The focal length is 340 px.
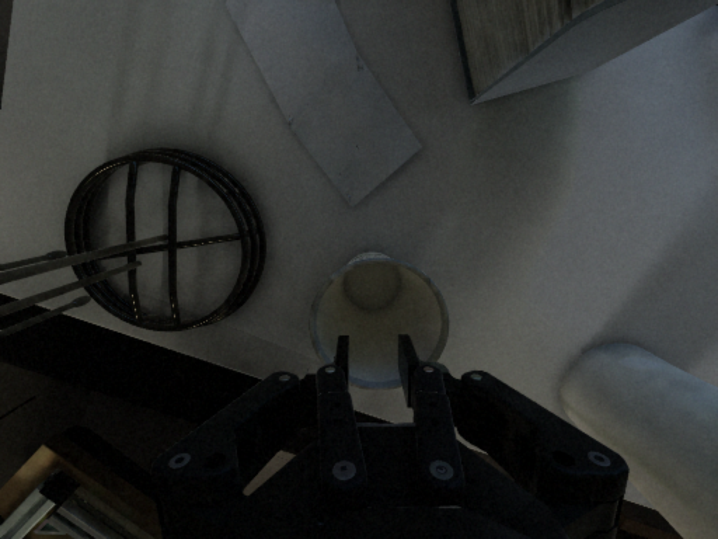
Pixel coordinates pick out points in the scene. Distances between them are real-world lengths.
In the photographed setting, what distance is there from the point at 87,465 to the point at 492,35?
0.788m

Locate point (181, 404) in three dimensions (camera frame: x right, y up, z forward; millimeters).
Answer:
(-704, -537, 1333)

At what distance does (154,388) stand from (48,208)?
124.4cm

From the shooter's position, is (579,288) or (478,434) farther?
(579,288)

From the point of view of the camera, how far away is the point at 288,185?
11.97 inches

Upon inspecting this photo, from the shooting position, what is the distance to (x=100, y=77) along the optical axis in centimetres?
28.5

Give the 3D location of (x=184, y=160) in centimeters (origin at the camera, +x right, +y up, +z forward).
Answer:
(-14.5, 9.1, 28.0)

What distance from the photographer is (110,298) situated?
1.016 feet

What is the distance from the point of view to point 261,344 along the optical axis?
1.114ft

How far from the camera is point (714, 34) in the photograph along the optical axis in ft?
0.900

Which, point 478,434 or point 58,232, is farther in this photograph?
point 58,232

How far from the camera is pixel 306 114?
287 mm

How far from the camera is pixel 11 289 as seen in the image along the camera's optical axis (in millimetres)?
328

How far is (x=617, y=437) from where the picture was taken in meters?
0.272

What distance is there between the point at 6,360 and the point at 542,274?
1854 millimetres

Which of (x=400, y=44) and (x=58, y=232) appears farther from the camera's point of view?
(x=58, y=232)
